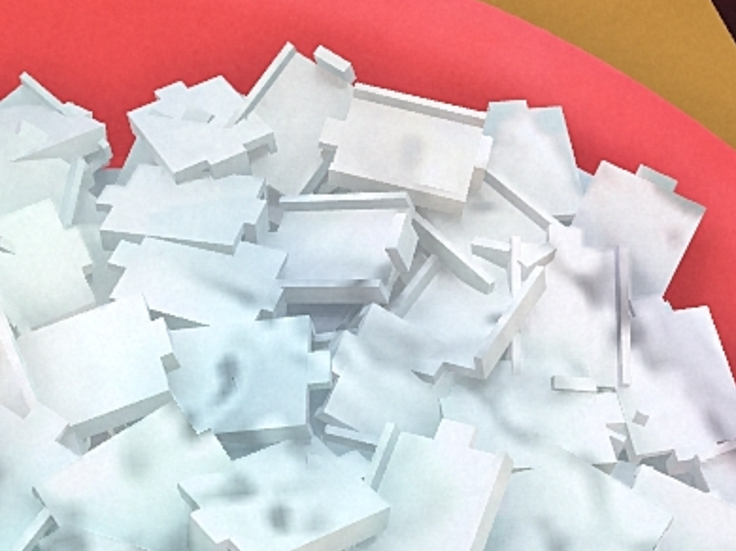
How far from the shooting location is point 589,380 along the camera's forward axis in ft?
0.543

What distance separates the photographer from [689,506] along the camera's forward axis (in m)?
0.159

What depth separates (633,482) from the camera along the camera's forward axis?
0.166 metres

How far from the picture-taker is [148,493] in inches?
5.81

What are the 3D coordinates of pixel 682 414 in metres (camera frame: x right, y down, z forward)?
(0.036, 0.016, 0.168)

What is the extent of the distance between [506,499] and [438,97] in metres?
0.064

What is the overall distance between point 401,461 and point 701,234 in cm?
5.7

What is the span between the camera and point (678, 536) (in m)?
0.158

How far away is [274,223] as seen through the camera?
0.185 m

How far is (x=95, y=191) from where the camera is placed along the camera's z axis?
19.3 centimetres

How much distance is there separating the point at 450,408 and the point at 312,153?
4.2 cm

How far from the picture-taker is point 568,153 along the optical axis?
18.8 cm

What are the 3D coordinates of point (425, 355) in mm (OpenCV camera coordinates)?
(6, 9, 163)

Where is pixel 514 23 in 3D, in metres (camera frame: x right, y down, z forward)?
(0.020, -0.035, 0.199)

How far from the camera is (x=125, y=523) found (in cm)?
14.6
